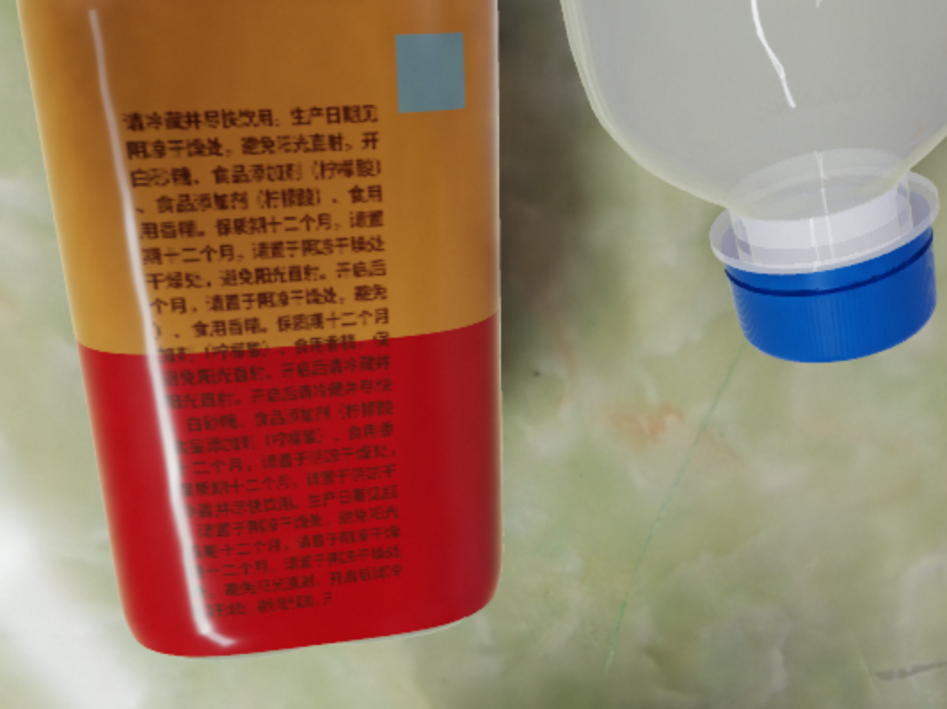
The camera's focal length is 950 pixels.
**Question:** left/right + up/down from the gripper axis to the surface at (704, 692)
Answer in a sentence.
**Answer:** The gripper should go 5.3 centimeters to the right and 10.4 centimeters down.

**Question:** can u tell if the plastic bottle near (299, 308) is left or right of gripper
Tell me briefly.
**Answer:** Hmm, left.

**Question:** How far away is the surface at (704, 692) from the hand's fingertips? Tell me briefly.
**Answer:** About 16.7 centimeters.

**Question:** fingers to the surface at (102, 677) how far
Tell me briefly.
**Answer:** About 14.4 centimeters.

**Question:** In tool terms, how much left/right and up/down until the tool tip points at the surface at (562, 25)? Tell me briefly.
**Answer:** Roughly 1.3 centimeters to the right and 4.3 centimeters up.

